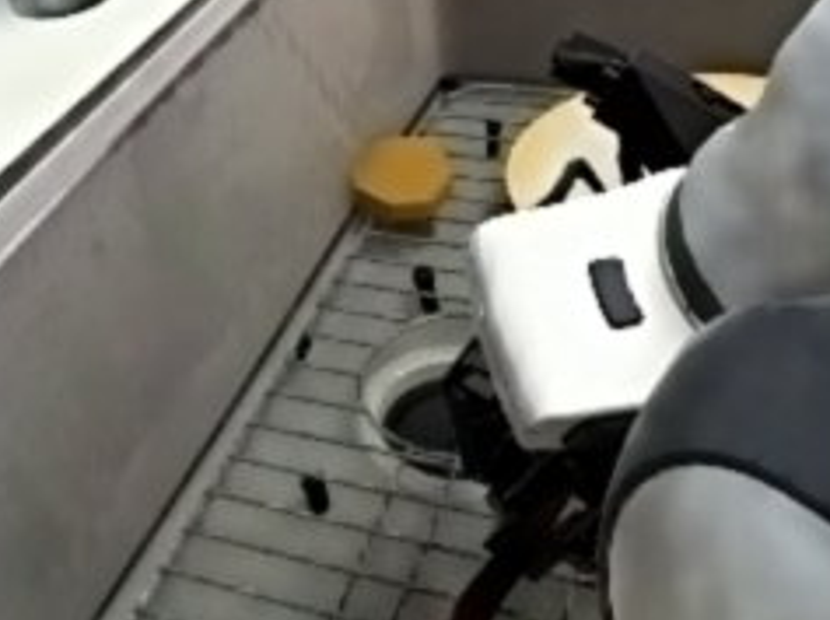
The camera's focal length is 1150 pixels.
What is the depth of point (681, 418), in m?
0.186
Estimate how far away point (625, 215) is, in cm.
31.5
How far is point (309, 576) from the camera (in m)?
0.595
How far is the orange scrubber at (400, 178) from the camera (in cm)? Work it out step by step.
Actual size: about 6.7 cm
Edge pixels: (354, 178), (451, 178)
Apparent size = 451 - 354 = 97 px
Depth = focal length * actual size / apparent size = 1150 * 6.7 / 97 = 79.4 cm
